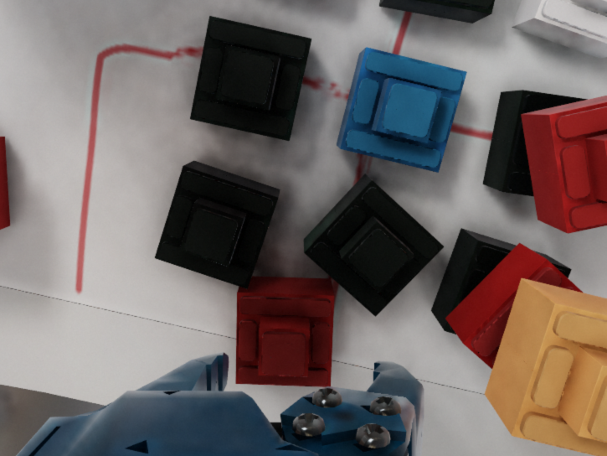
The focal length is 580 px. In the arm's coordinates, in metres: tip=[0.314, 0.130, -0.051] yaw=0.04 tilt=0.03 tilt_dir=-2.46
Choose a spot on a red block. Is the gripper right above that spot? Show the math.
Red block: at (285, 310)
Where the gripper would land: (274, 347)
Offset right in the picture ≈ 0.002 m
Offset up in the picture ≈ 0.009 m
Picture right, in the arm's axes = (cos(yaw), sin(yaw)) = (cos(0.04), sin(0.04)) = (0.999, 0.040)
Picture up, in the arm's axes = (-sin(yaw), cos(yaw)) = (-0.040, 0.999)
Move = offset right × picture right + offset up × picture up = 0.002 × (0.999, 0.040) + 0.009 × (-0.040, 0.999) = (0.002, 0.009) m
Goal = tip + move = (0.314, 0.130) + (0.002, 0.009) = (0.316, 0.139) m
Distance to move = √(0.002² + 0.009²) = 0.009 m
Lined up (within 0.02 m)? 0.009 < 0.02, so yes
